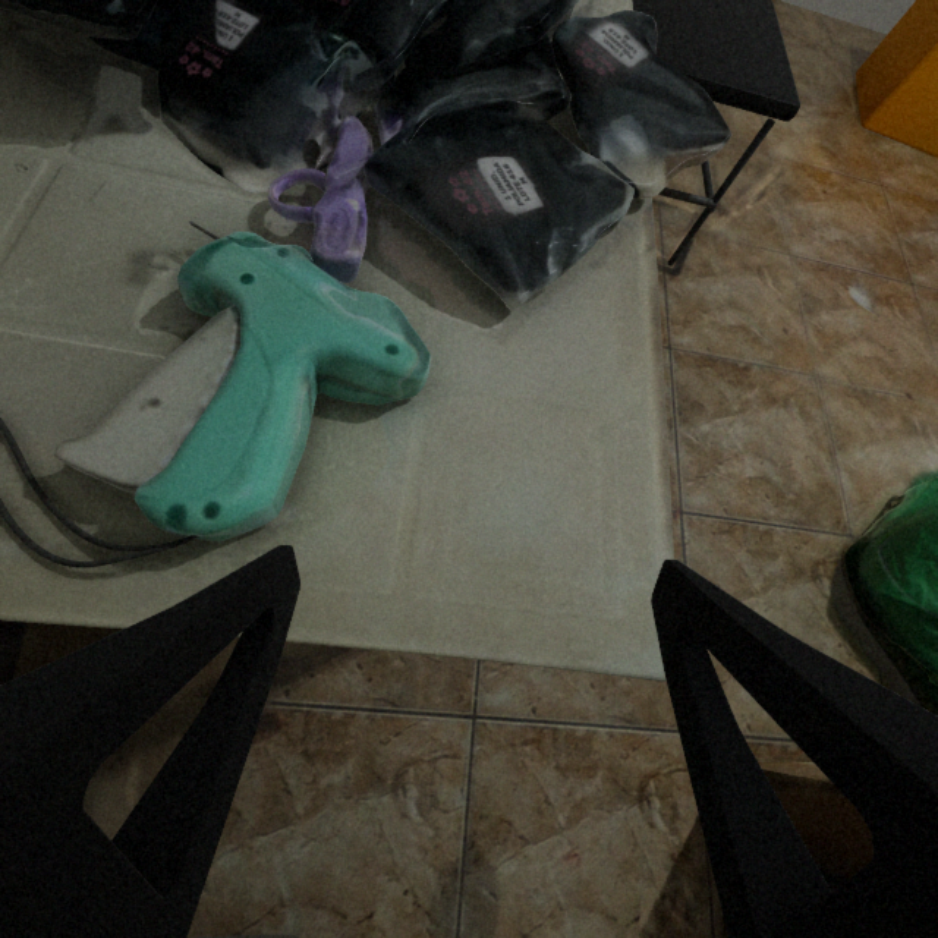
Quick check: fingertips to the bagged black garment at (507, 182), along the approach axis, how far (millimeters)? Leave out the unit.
223

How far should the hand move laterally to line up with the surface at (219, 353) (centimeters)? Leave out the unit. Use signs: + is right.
-11.1

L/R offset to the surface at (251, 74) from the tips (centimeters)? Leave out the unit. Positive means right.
-13.6

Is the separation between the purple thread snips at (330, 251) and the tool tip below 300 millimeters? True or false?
True.

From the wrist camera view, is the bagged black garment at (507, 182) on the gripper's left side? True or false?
False.

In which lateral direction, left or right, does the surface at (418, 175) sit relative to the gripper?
left

